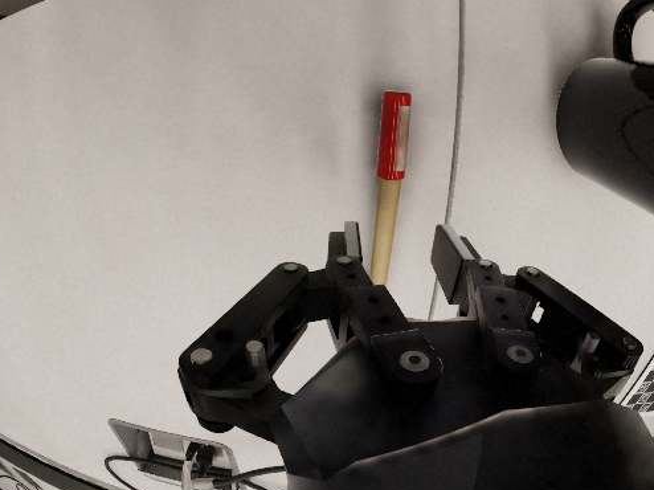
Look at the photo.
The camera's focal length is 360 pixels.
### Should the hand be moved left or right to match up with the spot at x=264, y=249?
Hmm, left.

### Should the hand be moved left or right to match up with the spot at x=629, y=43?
Hmm, right.

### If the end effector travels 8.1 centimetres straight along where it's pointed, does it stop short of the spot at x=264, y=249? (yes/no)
No.

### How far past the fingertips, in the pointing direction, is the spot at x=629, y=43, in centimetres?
It's 2.3 centimetres.

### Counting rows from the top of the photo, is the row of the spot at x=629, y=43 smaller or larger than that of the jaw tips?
The row number is smaller for the spot at x=629, y=43.

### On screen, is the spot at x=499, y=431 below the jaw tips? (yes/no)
Yes.

